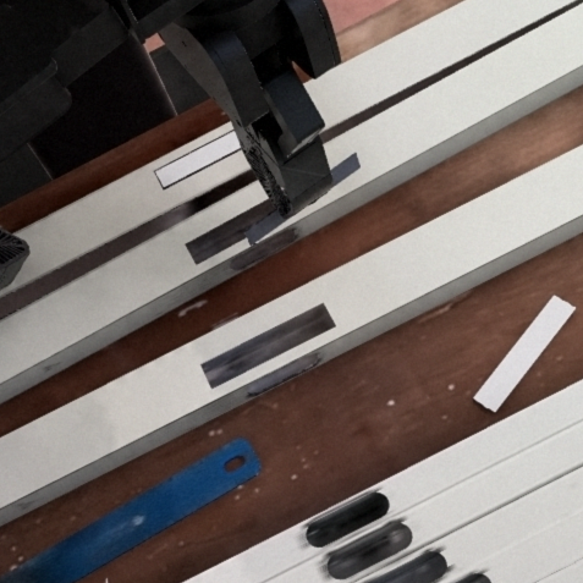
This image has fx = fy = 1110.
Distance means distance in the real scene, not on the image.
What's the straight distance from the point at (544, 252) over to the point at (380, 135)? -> 4.8 in
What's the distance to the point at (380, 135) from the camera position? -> 26.3 in
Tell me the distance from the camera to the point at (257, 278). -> 26.0 in
